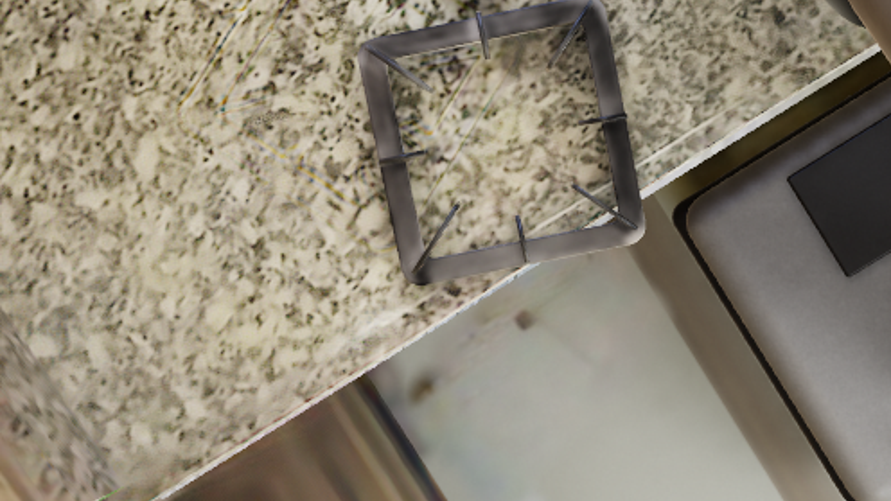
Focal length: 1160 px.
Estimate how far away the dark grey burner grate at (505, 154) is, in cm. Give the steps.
True size ≈ 18.0 cm
Endpoints: (477, 12), (528, 265)
Size in the image = √((528 - 477)² + (265 - 12)²) = 258 px
Distance = focal length · true size / size in the image = 1160 · 18.0 / 258 = 80.9 cm
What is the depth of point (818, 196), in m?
1.454
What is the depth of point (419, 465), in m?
1.676
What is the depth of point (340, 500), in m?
1.296
